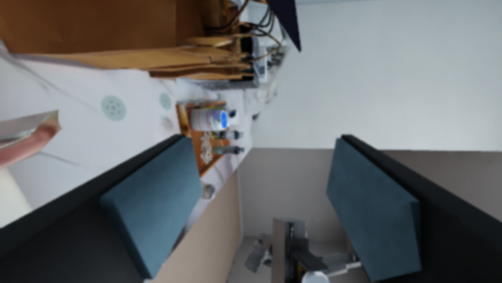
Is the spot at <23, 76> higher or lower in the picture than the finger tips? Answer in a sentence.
The spot at <23, 76> is higher in the picture.

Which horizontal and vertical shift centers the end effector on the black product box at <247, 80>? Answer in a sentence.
In the plane perpendicular to the gripper's axis, the tool must move to align with the black product box at <247, 80> by 46 mm to the left and 30 mm up.

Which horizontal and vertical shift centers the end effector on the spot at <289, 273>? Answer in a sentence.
In the plane perpendicular to the gripper's axis, the tool must move to align with the spot at <289, 273> by 42 mm to the right and 280 mm down.

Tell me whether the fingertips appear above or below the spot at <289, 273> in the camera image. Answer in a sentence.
In the camera image, the fingertips are above the spot at <289, 273>.

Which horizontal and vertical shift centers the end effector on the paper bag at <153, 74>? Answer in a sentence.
In the plane perpendicular to the gripper's axis, the tool must move to align with the paper bag at <153, 74> by 202 mm to the left and 42 mm up.

